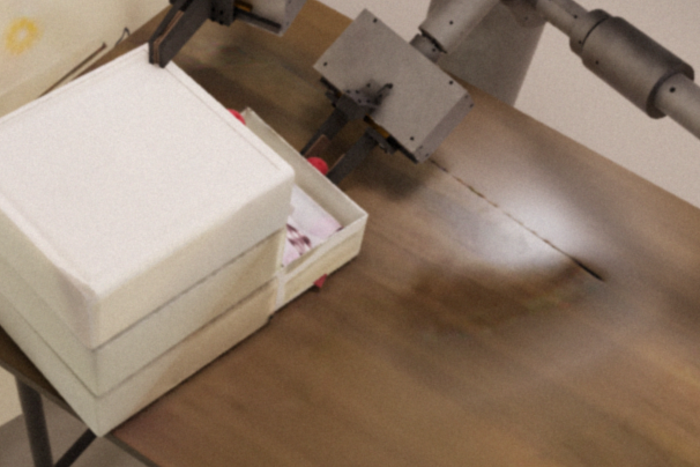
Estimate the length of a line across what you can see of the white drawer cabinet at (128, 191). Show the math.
Real size ≈ 27.6 cm
Edges: (57, 88), (234, 345)
Size in the image = √((234 - 57)² + (345 - 88)²) = 312 px
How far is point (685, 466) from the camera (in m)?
0.96
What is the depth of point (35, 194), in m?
0.74
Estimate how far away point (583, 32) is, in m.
0.98
